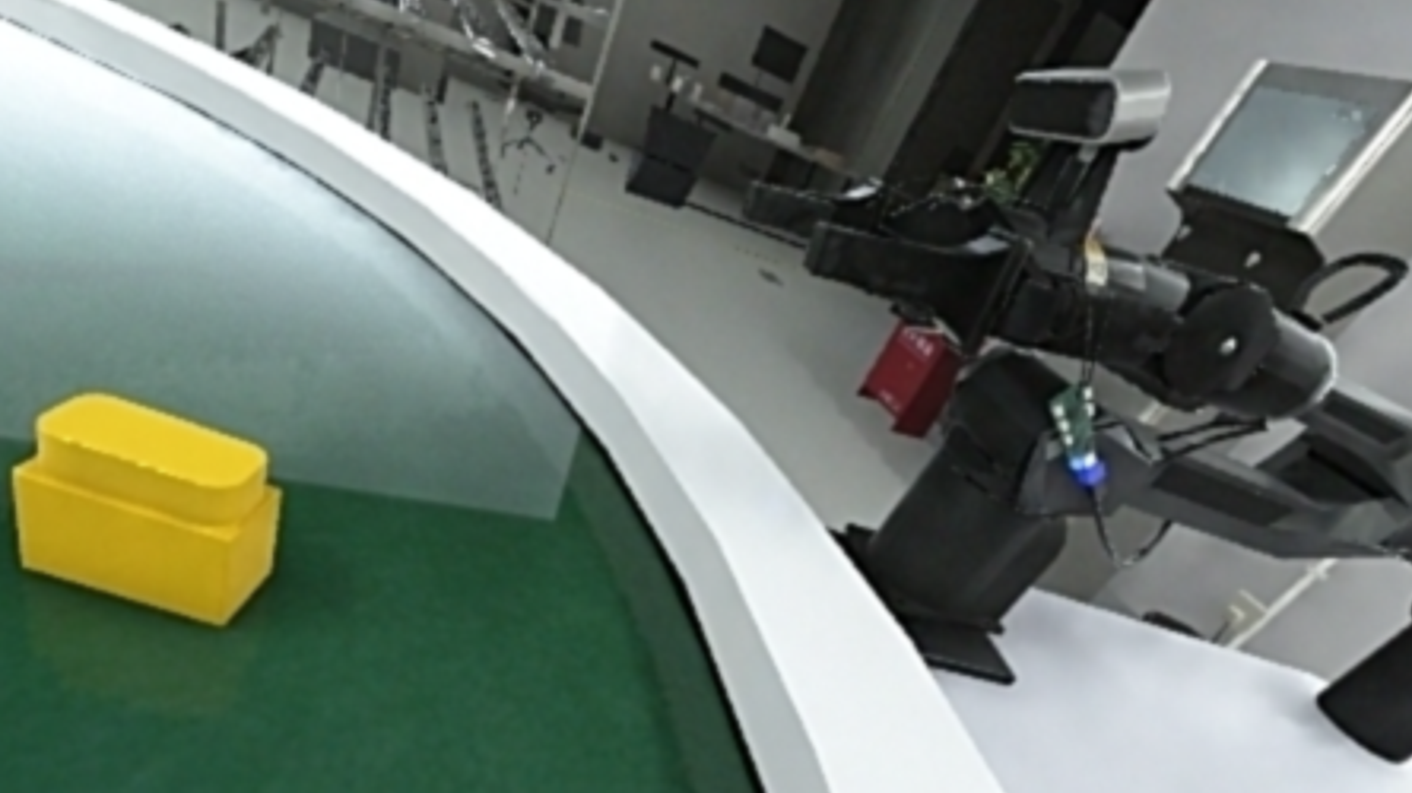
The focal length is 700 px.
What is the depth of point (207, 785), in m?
0.19
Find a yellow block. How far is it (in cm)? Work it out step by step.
Position in the image: (125, 518)
Edges: (119, 596), (174, 415)
Apparent span = √((174 - 119)² + (596 - 415)²) = 189 px
Real span ≈ 6.2 cm
Distance from the camera = focal length × real span / apparent span = 700 × 6.2 / 189 = 23.0 cm
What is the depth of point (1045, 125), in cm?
30.1
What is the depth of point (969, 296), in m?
0.28
